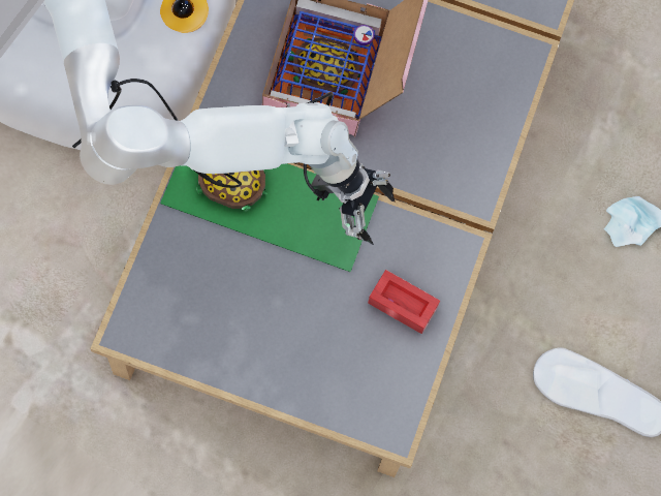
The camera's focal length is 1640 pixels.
(1) Using depth, how far is the white slipper at pixel 579,374 from the wide table at pixel 261,309?
Solution: About 0.7 meters.
(2) Range to the red rectangular block at pixel 396,300?
Solution: About 3.0 meters.
(3) What distance is the box at pixel 403,29 from the camera at?
Solution: About 3.0 meters.
